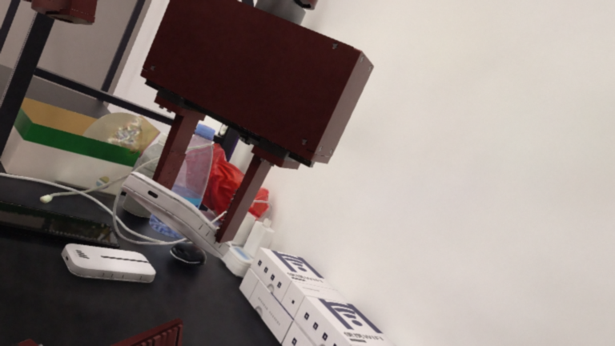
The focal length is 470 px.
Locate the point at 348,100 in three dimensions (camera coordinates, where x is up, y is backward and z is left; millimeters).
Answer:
(52, -342, -30)

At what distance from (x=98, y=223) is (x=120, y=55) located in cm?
137.1

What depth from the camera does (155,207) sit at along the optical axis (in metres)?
0.322

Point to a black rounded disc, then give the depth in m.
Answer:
(182, 251), 0.712 m

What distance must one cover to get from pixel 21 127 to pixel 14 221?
25.4 centimetres

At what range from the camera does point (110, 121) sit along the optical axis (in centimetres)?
84.6

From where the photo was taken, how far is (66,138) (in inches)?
31.38

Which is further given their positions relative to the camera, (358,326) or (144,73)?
(358,326)

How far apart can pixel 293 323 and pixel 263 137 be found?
34.7cm

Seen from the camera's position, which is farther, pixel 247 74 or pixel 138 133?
pixel 138 133

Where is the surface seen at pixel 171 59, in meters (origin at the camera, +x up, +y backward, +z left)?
(0.088, -0.368, 0.105)

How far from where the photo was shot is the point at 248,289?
707mm

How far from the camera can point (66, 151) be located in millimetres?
803

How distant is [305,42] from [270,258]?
0.424 meters

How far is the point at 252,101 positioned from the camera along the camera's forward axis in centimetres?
34.4

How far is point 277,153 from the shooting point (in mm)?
339

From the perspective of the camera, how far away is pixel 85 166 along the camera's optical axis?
831mm

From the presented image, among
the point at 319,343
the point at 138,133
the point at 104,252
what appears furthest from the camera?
the point at 138,133
